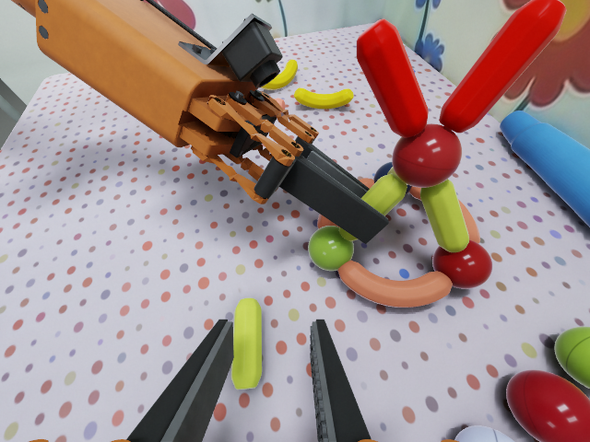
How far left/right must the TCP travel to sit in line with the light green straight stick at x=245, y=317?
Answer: I'd say 2.1 cm to the left.
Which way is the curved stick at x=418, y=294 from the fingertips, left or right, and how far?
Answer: Roughly 9.3 cm to the right for the curved stick at x=418, y=294.
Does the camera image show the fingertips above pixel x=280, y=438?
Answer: Yes.
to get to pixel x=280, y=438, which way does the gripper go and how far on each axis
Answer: Move the gripper 0.4 cm to the right, 6.6 cm down and 0.9 cm forward.
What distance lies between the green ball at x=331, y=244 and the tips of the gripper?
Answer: 7.5 cm from the fingertips.
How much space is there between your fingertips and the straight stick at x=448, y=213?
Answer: Something like 12.3 cm.
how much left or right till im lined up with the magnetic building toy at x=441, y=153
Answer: Roughly 8.5 cm to the right.
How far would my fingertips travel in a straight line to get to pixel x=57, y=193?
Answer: 29.1 cm in a straight line.
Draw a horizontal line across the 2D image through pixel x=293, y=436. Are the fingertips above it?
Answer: Yes.
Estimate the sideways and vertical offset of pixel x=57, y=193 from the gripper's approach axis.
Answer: The in-plane displacement from the gripper axis to pixel x=57, y=193 amounts to 24.1 cm to the left and 7.6 cm up.
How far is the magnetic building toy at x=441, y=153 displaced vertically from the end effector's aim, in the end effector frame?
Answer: Just 9.4 cm up.
